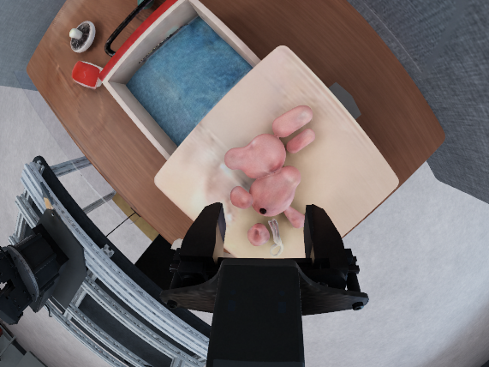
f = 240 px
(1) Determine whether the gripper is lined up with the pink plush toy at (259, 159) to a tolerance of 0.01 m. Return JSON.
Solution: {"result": false}
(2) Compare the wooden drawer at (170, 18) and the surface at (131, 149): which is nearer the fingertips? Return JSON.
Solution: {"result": "wooden drawer at (170, 18)"}
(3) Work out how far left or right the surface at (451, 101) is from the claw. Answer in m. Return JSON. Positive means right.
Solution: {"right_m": 0.222}
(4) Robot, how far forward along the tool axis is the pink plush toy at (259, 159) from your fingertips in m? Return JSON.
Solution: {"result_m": 0.025}
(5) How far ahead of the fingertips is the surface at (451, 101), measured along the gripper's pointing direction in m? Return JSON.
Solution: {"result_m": 0.132}
